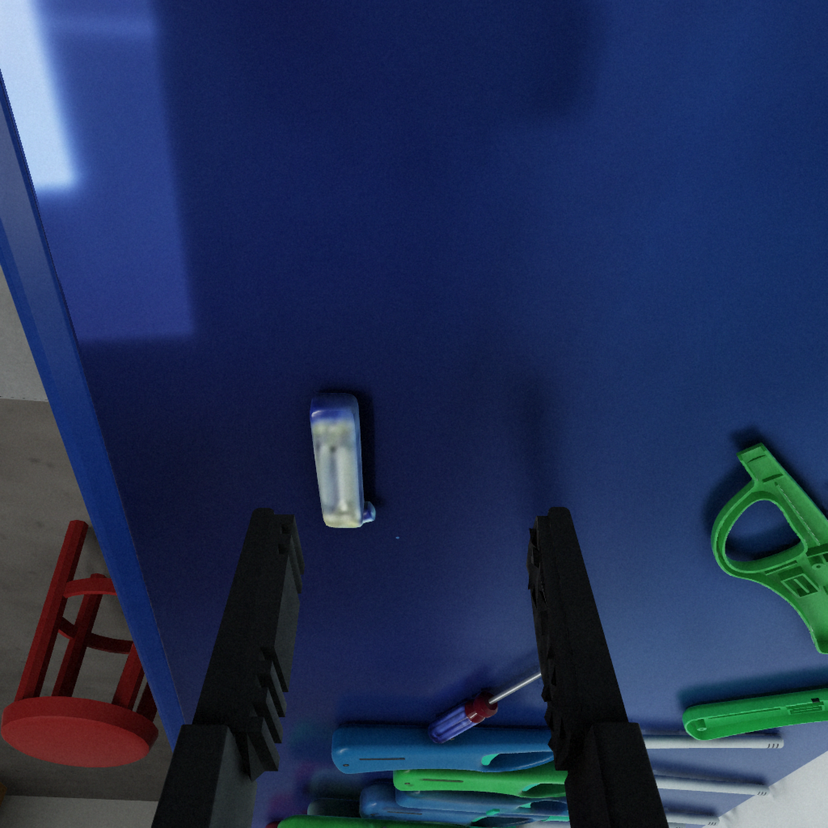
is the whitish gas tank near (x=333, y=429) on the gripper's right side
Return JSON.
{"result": false}
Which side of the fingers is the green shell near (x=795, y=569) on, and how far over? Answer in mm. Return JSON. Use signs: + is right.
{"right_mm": 154}
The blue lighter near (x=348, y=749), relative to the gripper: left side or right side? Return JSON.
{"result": "left"}
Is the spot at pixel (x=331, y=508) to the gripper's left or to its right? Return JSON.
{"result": "left"}
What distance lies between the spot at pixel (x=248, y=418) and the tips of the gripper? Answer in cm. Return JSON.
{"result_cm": 11.0}
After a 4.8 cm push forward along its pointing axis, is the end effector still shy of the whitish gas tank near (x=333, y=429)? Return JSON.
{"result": true}
